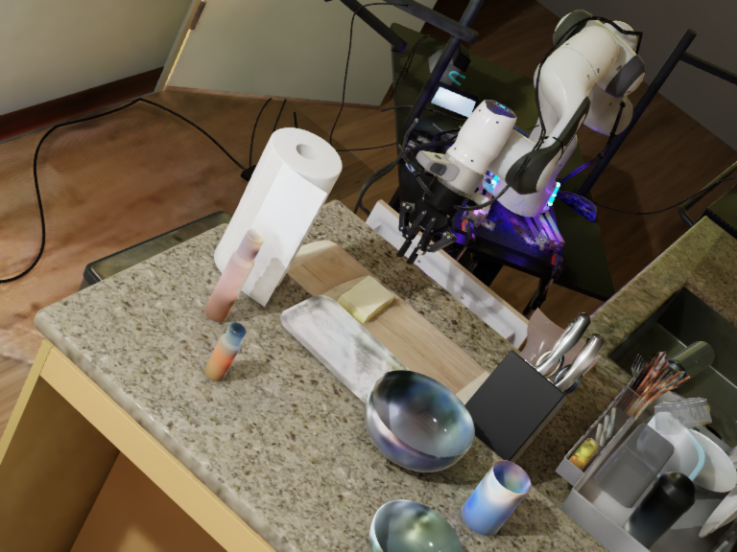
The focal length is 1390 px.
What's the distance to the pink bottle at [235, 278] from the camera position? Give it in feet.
Looks like 7.7 ft.
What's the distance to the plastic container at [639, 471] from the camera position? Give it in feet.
Looks like 8.6 ft.
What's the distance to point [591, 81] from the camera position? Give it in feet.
Looks like 9.4 ft.
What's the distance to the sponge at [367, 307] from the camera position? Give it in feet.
Looks like 8.9 ft.
